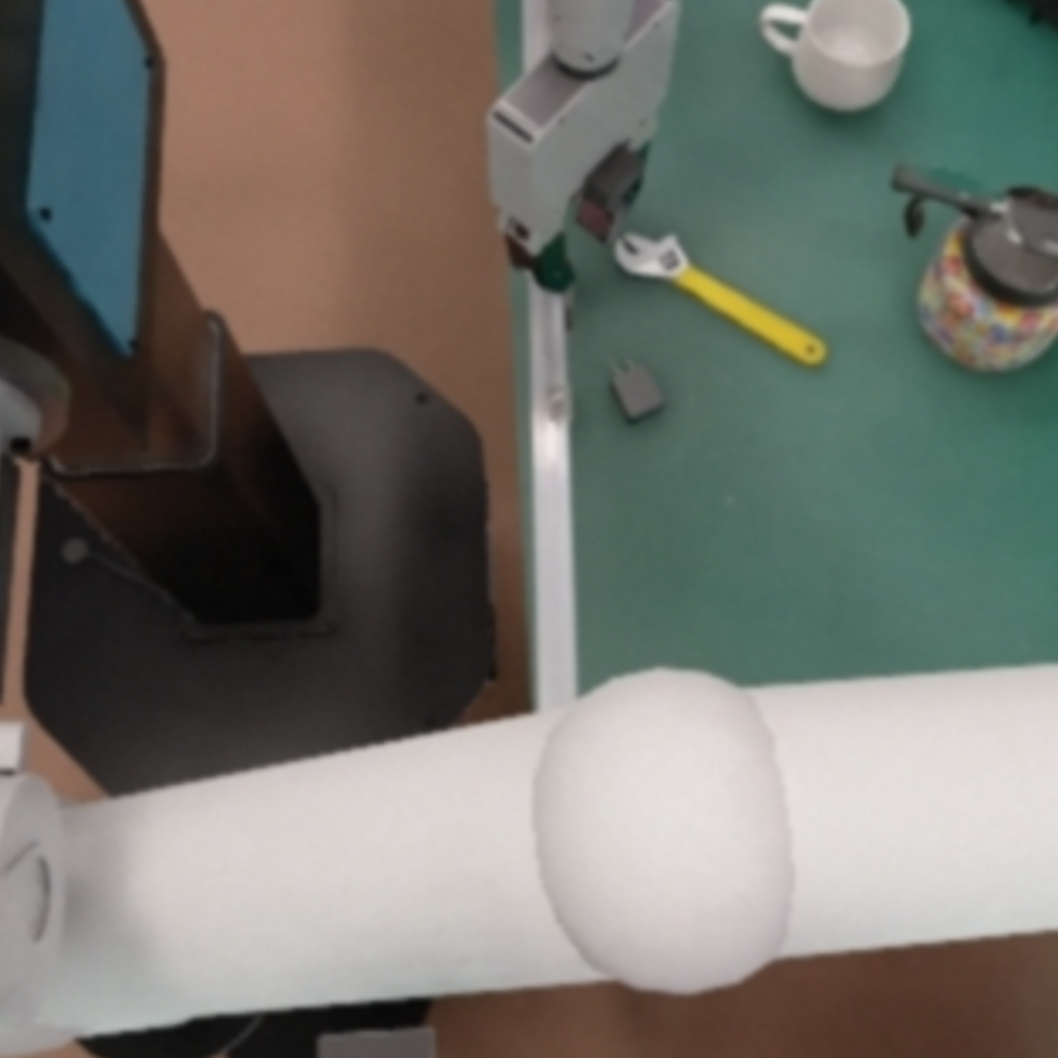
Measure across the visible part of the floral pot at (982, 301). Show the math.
Real span ≈ 11.3 cm
Edge pixels: (930, 260), (1057, 333)
Span in the image = √((1057 − 930)² + (333 − 260)²) = 146 px
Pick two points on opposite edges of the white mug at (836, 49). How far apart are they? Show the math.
Real span ≈ 10.5 cm
Edge pixels: (791, 65), (909, 26)
Span in the image = √((909 − 791)² + (65 − 26)²) = 124 px
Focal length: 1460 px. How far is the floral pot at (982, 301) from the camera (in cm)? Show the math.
Depth = focal length × real span / span in the image = 1460 × 11.3 / 146 = 113.0 cm
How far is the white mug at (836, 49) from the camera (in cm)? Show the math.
Depth = focal length × real span / span in the image = 1460 × 10.5 / 124 = 123.6 cm
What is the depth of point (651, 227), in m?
1.27
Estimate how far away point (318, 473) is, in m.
1.69
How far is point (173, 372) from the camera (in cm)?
104.2
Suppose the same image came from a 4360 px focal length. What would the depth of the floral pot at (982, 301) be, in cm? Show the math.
Depth = focal length × real span / span in the image = 4360 × 11.3 / 146 = 337.5 cm
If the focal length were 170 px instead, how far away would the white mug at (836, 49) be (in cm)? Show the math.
Depth = focal length × real span / span in the image = 170 × 10.5 / 124 = 14.4 cm
